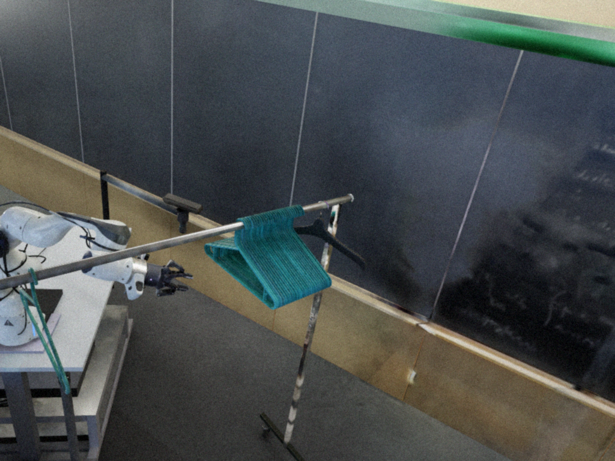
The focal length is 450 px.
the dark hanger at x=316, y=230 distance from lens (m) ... 1.7
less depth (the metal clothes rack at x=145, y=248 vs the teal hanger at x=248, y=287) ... metal clothes rack
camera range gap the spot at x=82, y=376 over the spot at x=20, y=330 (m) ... 0.4
